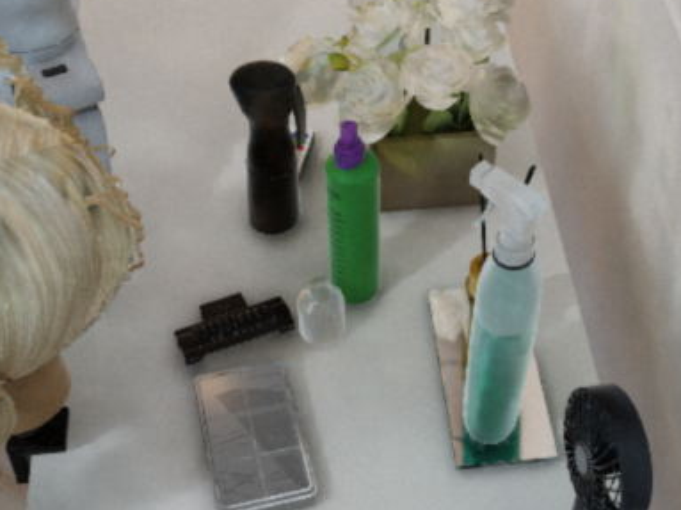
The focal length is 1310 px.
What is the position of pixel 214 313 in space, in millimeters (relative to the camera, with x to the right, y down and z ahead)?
(-109, 51, 1162)

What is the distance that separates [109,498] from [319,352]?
213 millimetres

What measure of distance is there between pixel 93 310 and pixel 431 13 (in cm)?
44.1

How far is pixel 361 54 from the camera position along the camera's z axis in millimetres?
1191

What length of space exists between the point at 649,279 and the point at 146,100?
573 millimetres

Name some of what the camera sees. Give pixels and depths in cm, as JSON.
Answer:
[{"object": "small clear bottle", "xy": [317, 324], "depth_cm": 112.6}, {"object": "potted white flowers", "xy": [454, 116], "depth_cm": 123.4}, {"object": "dark spray bottle", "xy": [276, 164], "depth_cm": 117.4}, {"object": "clear plastic cases", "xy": [233, 429], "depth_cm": 106.9}, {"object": "black handheld fan", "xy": [591, 430], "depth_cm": 85.7}]

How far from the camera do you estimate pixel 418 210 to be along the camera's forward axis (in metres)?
1.259

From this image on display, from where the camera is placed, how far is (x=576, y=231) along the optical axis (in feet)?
5.833

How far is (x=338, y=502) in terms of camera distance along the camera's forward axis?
1044 millimetres

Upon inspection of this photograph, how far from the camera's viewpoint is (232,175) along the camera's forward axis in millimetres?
1303

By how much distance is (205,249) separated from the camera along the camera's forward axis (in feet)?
4.051

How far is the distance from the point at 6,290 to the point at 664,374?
2.542 feet

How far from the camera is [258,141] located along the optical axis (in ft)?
3.804

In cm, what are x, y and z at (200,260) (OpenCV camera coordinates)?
(-12.9, 0.4, 122.6)

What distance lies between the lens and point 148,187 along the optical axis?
4.248 feet
